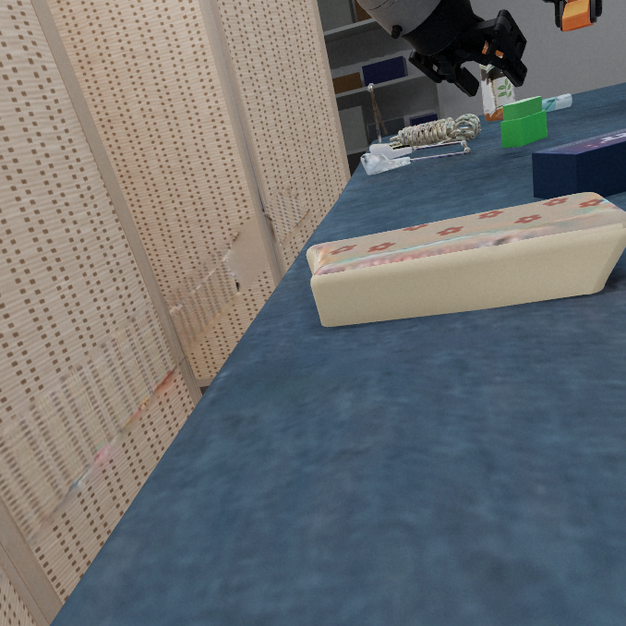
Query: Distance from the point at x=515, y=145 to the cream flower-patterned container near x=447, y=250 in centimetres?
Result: ~53.2cm.
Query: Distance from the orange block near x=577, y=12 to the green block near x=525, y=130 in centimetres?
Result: ~18.6cm.
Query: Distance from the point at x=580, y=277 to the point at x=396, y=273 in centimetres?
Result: ~8.2cm.
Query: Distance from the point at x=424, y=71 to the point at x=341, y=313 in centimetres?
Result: ~52.9cm.
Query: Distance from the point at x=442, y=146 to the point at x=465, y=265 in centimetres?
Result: ~68.0cm.
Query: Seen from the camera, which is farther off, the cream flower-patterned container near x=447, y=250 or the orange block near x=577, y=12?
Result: The orange block.
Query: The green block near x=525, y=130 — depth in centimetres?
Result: ~66.9cm.
